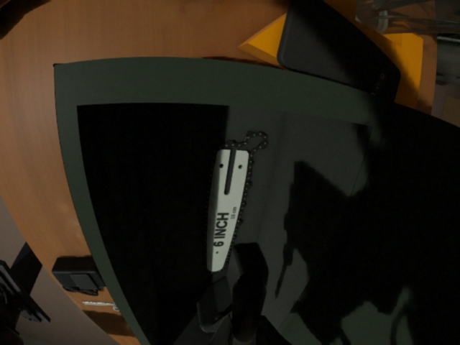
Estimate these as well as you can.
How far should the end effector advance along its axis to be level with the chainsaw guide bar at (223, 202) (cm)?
13.2 cm.
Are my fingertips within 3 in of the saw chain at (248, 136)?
no
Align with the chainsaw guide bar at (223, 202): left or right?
left
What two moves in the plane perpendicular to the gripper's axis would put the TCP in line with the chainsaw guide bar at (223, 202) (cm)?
Left: 1.5 cm, then up: 4.9 cm.
